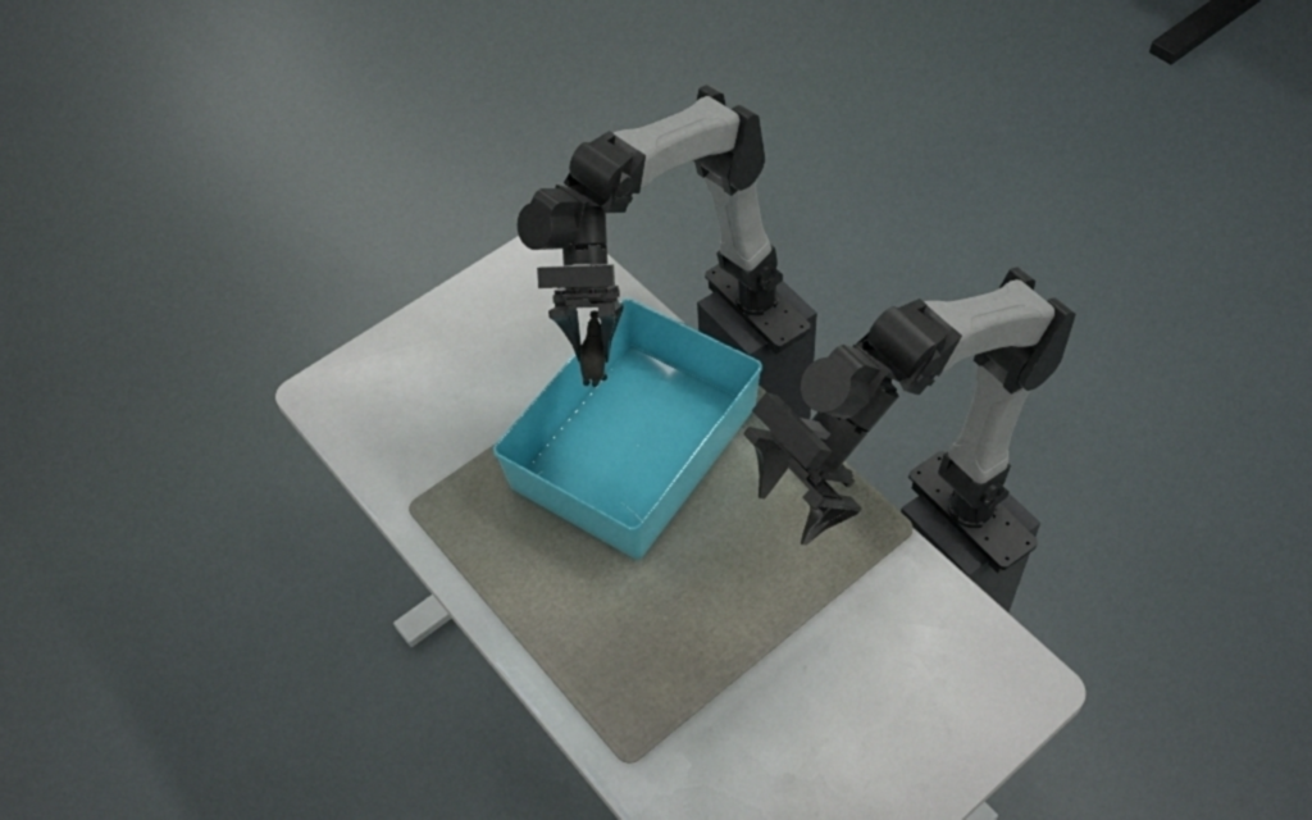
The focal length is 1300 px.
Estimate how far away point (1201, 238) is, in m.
2.95
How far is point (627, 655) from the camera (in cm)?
165.1
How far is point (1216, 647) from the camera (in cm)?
237.4
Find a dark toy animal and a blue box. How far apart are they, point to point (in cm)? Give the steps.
Dark toy animal: pixel (596, 358), depth ≈ 168.1 cm
Blue box: pixel (611, 490), depth ≈ 179.4 cm
Offset in the image plane ≈ 17.9 cm
Depth offset = 179.4 - 168.1 = 11.3 cm
Total distance = √(offset in the image plane² + depth offset²) = √(17.9² + 11.3²) = 21.2 cm
